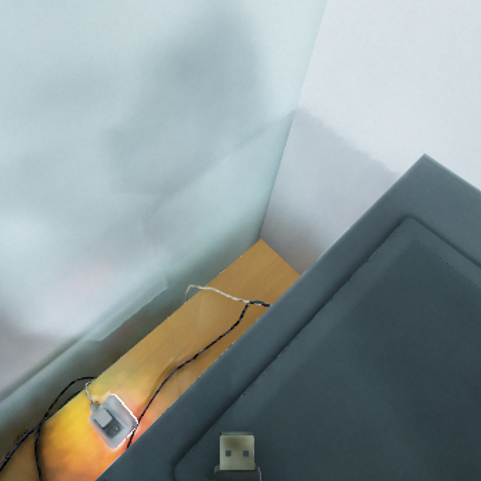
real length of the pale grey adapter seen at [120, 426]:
0.073 m.
